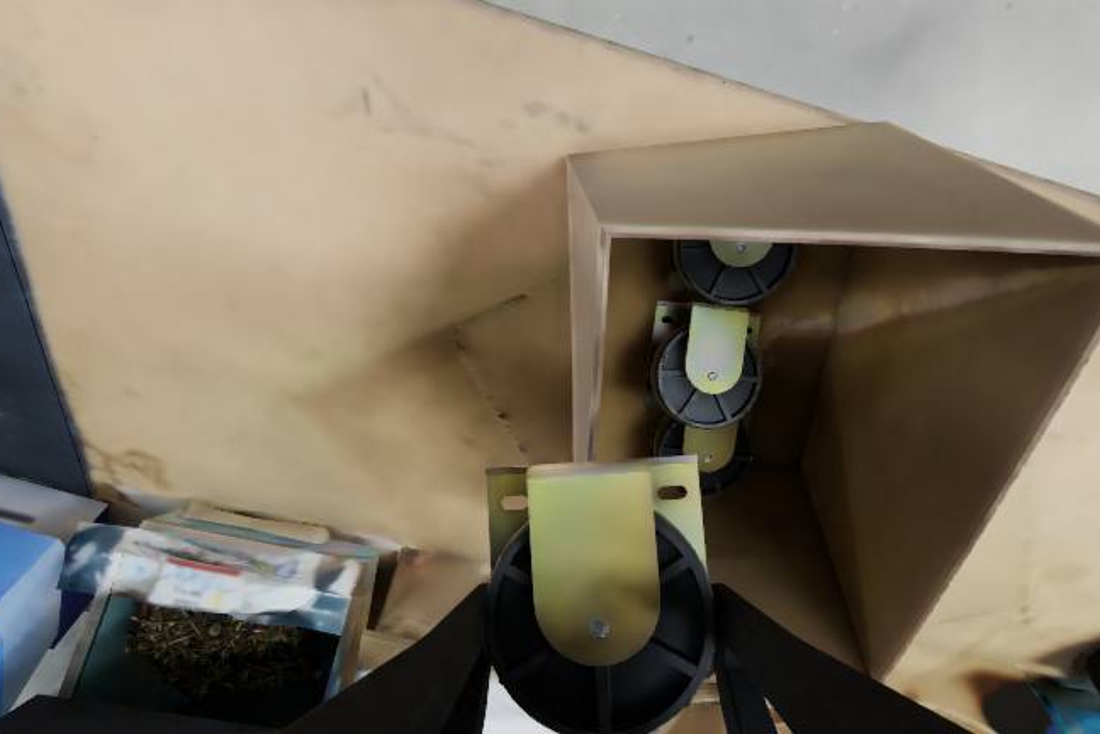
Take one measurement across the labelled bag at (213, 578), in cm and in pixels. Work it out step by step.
Physical span ≈ 14.7 cm
Edge pixels: (64, 552), (349, 602)
Span in the image = √((349 - 64)² + (602 - 552)²) = 289 px
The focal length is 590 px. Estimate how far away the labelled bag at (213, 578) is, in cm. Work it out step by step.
Distance = focal length · physical span / span in the image = 590 · 14.7 / 289 = 30.0 cm
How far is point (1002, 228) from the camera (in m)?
0.14
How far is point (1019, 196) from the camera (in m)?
0.16
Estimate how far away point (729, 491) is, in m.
0.32
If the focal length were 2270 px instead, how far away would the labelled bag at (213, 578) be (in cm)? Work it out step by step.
Distance = focal length · physical span / span in the image = 2270 · 14.7 / 289 = 115.5 cm
